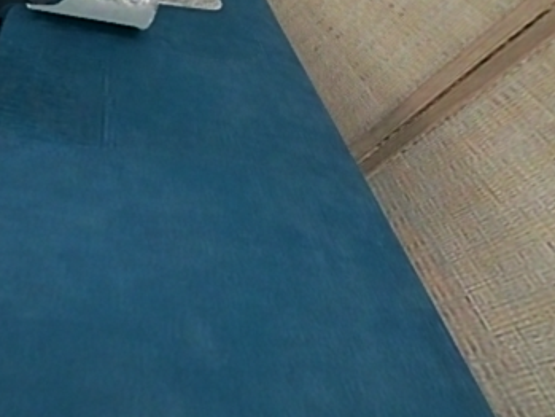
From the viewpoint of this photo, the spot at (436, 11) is 0.619 m away.
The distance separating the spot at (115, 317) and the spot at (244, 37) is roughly 0.317 m.
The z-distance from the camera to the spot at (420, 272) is 0.635 m.
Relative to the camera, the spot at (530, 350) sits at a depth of 0.545 m.
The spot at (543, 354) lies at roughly 0.538 m from the camera.
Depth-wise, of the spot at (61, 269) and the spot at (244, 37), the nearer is the spot at (61, 269).
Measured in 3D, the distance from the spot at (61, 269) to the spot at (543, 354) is 0.514 m.
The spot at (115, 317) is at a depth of 0.168 m.
